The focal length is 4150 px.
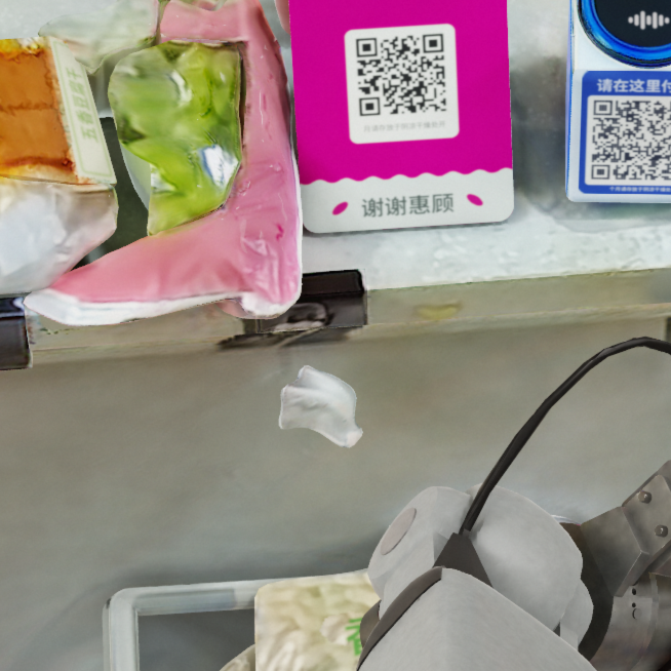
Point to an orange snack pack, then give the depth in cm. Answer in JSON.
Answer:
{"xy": [61, 123], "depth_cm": 220.2}

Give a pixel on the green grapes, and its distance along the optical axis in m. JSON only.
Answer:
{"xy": [130, 73], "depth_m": 2.202}

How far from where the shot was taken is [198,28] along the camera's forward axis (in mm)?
2199

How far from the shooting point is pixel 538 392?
2333mm

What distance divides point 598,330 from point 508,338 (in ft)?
0.164

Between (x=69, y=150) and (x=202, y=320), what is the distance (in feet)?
0.385

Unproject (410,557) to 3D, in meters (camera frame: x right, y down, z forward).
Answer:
(0.034, 0.101, 1.884)

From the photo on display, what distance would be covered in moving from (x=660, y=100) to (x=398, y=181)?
150 mm

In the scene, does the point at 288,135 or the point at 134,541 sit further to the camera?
the point at 134,541

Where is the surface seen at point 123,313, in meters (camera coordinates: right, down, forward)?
(-0.112, -0.012, 2.193)

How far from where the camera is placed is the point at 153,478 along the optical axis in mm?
2378

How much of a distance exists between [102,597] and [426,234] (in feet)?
1.245

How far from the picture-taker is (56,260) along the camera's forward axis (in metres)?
2.200

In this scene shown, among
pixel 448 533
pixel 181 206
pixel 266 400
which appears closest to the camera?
pixel 448 533

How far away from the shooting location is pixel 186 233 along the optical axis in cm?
217.3

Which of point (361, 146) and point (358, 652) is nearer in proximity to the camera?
point (361, 146)

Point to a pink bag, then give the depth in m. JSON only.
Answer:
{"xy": [262, 236], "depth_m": 2.182}

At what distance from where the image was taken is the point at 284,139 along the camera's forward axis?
7.246 feet

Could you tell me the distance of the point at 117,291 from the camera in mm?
2193

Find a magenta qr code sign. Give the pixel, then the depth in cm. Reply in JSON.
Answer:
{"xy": [373, 44], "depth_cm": 218.3}

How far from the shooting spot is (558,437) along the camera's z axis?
2.375 metres
